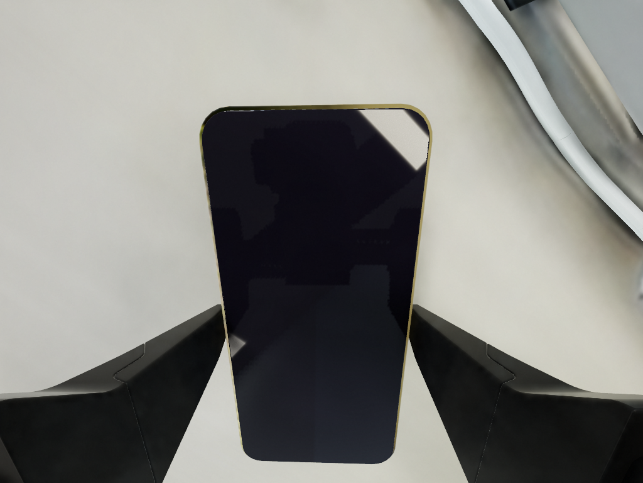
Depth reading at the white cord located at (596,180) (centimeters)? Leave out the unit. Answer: 14.3
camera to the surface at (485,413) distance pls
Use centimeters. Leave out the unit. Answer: 6.4
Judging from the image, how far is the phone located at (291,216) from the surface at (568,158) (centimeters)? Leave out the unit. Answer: 16.1
